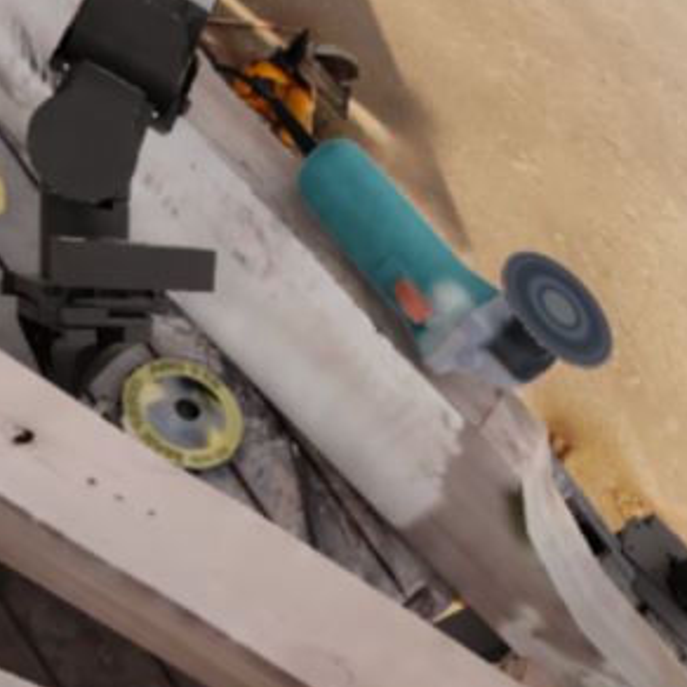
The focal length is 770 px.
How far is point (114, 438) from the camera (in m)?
0.45
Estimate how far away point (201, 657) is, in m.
0.45
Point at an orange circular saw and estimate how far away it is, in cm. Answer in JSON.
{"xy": [332, 69], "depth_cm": 217.0}
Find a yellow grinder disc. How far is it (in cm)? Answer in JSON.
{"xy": [163, 382], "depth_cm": 63.5}
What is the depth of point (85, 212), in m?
0.48
